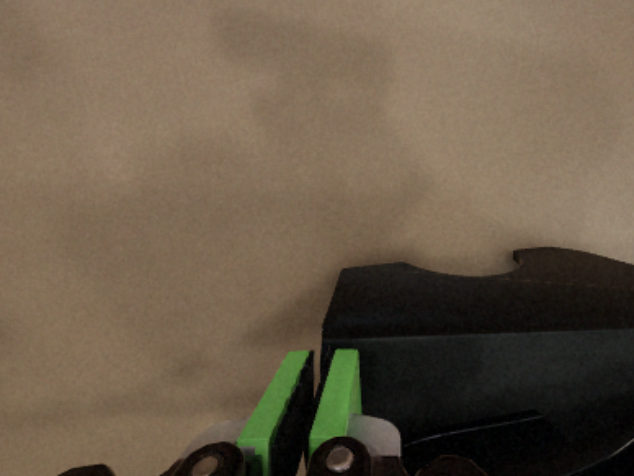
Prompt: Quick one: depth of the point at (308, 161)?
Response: About 161 mm from the camera.

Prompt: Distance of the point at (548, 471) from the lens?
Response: Its depth is about 73 mm.

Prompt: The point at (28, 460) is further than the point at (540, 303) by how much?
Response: That's about 84 mm.

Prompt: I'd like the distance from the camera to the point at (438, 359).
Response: Maybe 99 mm.

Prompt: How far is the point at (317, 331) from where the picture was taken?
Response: It's roughly 184 mm from the lens.

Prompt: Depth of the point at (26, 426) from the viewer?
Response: It's 189 mm away.

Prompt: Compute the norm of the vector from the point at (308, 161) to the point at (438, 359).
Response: It comes to 112 mm.

